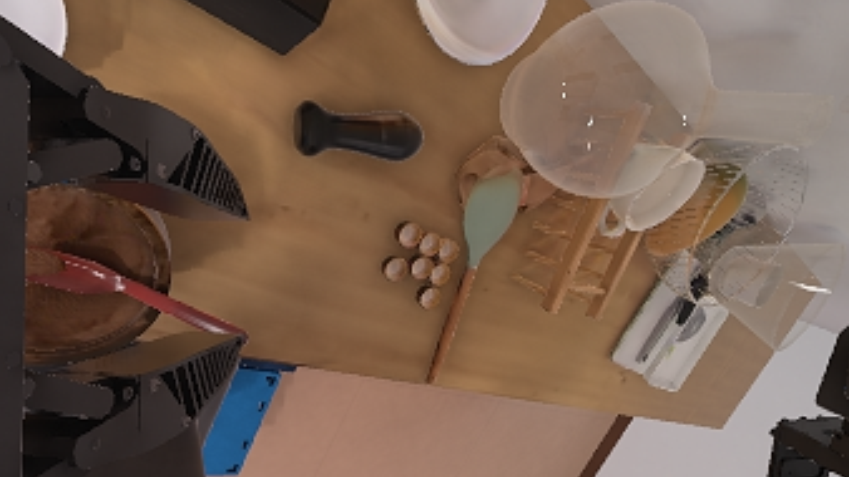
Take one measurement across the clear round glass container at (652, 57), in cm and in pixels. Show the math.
True span ≈ 14.0 cm
Edge pixels: (637, 0), (680, 158)
Span in the image = √((680 − 637)² + (158 − 0)²) = 164 px
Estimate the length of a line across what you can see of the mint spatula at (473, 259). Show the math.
True span ≈ 30.0 cm
Edge pixels: (432, 383), (502, 175)
Span in the image = √((502 − 432)² + (383 − 175)²) = 219 px
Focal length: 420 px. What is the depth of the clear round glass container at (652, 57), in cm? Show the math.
Depth = focal length × true span ÷ span in the image = 420 × 14.0 ÷ 164 = 35.9 cm
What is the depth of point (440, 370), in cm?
62.1
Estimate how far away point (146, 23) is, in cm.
31.9
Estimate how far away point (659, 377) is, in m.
0.969
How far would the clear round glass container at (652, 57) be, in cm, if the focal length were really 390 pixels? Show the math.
Depth = focal length × true span ÷ span in the image = 390 × 14.0 ÷ 164 = 33.3 cm
